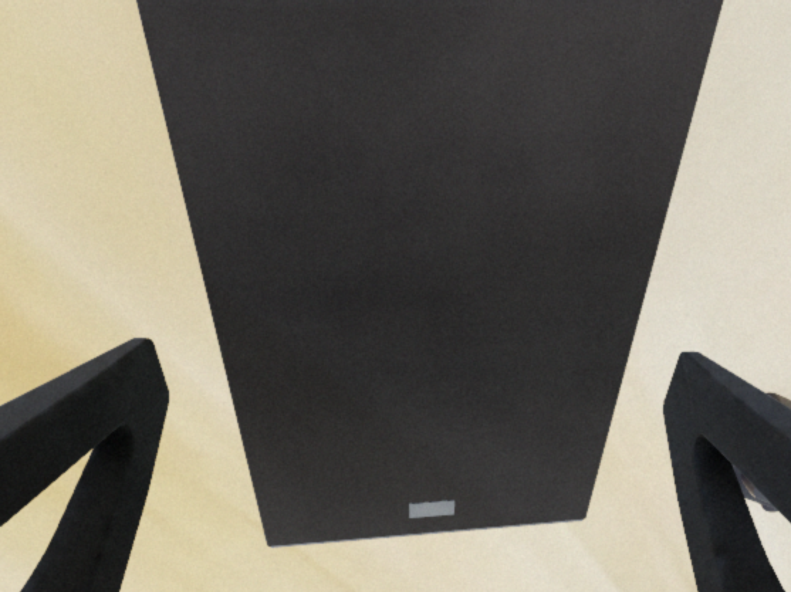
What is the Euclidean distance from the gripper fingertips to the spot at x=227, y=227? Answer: 4.2 cm
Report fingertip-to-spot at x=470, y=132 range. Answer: 4.2 cm
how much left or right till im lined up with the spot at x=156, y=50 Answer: left by 3.8 cm
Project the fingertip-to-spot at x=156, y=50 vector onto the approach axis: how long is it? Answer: 1.7 cm
